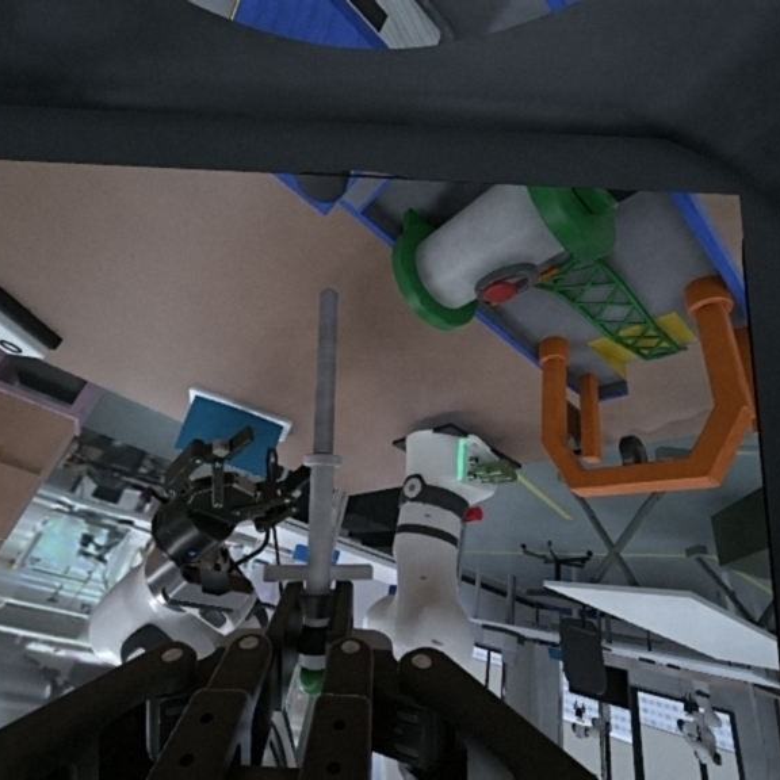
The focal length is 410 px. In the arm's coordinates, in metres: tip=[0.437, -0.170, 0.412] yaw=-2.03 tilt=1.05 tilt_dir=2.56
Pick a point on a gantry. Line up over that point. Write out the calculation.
Gantry: pixel (722, 440)
Going straight down, the gripper lands at: (447, 106)
Offset right in the picture ~ 0.151 m
Offset up in the picture ~ 0.006 m, after correcting for the viewing angle (in raw pixels, the point is below the landing spot)
Picture right, in the arm's axes = (cos(yaw), sin(yaw)) = (cos(-2.03), sin(-2.03)) = (-0.443, -0.896)
Picture up, in the arm's axes = (-sin(yaw), cos(yaw)) = (0.896, -0.443)
Move = offset right * picture right + offset up * picture up = 0.151 * (-0.443, -0.896) + 0.006 * (0.896, -0.443) = (-0.062, -0.138) m
New position = tip + move = (0.437, -0.170) + (-0.062, -0.138) = (0.375, -0.308) m
Length of the move = sqrt((-0.062)**2 + (-0.138)**2) = 0.151 m
Lined up before the move (within 0.02 m)? 0.151 >= 0.02, so no
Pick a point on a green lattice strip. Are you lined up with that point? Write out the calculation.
Green lattice strip: pixel (530, 280)
Going straight down, the gripper lands at: (447, 106)
Offset right in the picture ~ 0.058 m
Offset up in the picture ~ 0.043 m, after correcting for the viewing angle (in raw pixels, the point is below the landing spot)
Picture right, in the arm's axes = (cos(yaw), sin(yaw)) = (cos(-2.03), sin(-2.03)) = (-0.443, -0.896)
Picture up, in the arm's axes = (-sin(yaw), cos(yaw)) = (0.896, -0.443)
Move = offset right * picture right + offset up * picture up = 0.058 * (-0.443, -0.896) + 0.043 * (0.896, -0.443) = (0.013, -0.071) m
New position = tip + move = (0.437, -0.170) + (0.013, -0.071) = (0.450, -0.241) m
Length of the move = sqrt(0.013**2 + (-0.071)**2) = 0.072 m
Lined up (within 0.02 m)? 0.072 >= 0.02, so no
